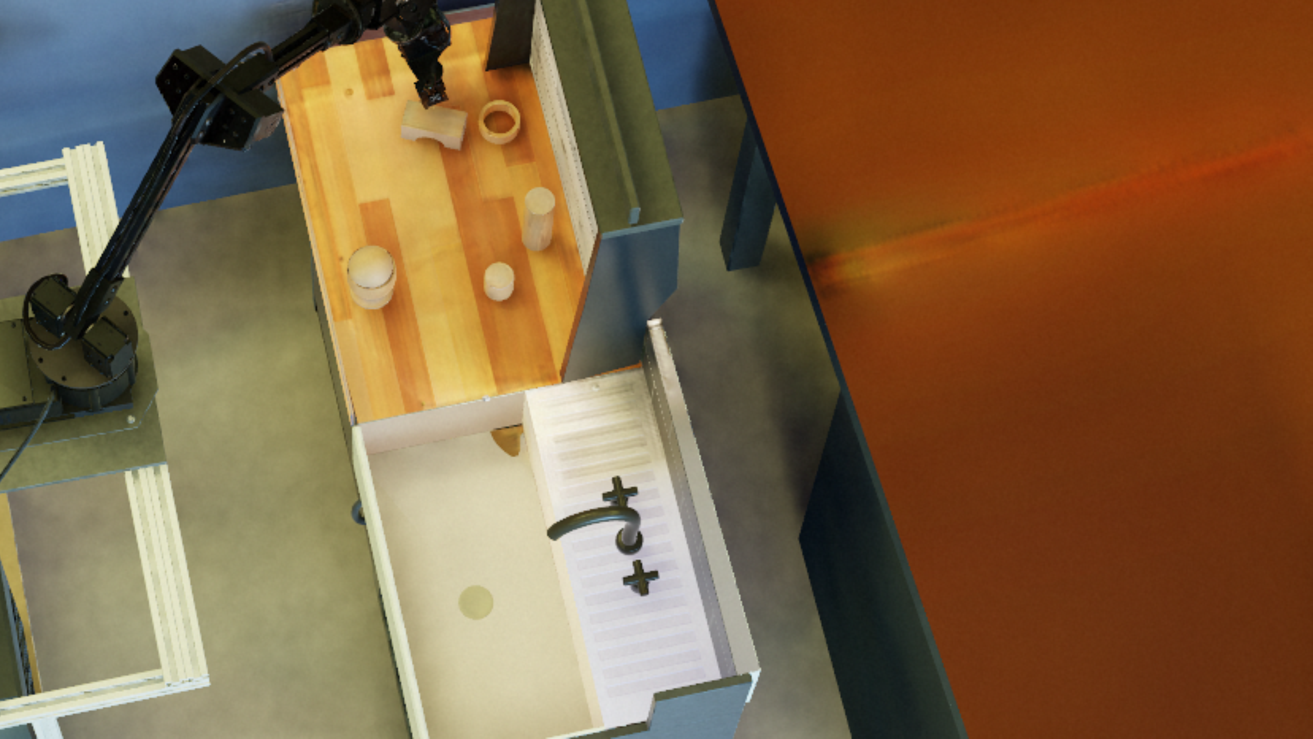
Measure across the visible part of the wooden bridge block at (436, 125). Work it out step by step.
Physical span: about 6.1 cm
Edges: (402, 118), (464, 131)
Span in pixels = sqrt((464 - 402)^2 + (131 - 118)^2) = 63 px
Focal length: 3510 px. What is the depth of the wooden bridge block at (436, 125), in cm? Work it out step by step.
Depth = focal length * physical span / span in pixels = 3510 * 6.1 / 63 = 339.9 cm
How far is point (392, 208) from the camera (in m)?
3.429
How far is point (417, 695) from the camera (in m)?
3.242
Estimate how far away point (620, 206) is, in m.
3.039
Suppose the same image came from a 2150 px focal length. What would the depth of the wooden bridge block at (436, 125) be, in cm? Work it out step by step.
Depth = focal length * physical span / span in pixels = 2150 * 6.1 / 63 = 208.2 cm
